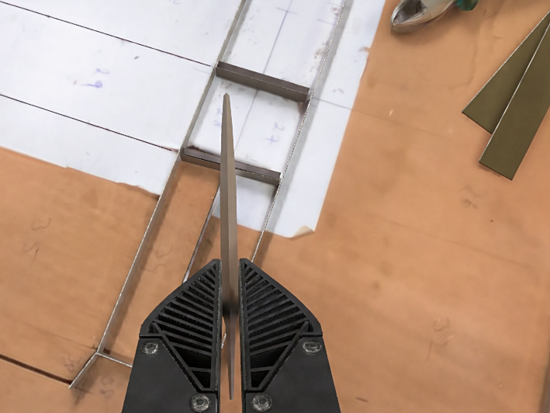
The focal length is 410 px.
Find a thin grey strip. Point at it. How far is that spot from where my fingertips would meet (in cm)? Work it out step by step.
Where the fingertips would meet: at (230, 287), depth ≈ 16.8 cm
Thin grey strip: at (226, 157), depth ≈ 18.1 cm
Ahead = object depth - fingertip depth = 18.1 - 16.8 = 1.3 cm
Right of the fingertips ≈ -0.1 cm
Down from the fingertips ≈ -5.6 cm
Distance = √(ahead² + right² + down²) = √(1.3² + (-0.1)² + (-5.6)²) = 5.7 cm
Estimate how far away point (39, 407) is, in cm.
23.4
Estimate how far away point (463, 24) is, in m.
0.283
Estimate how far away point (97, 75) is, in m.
0.279
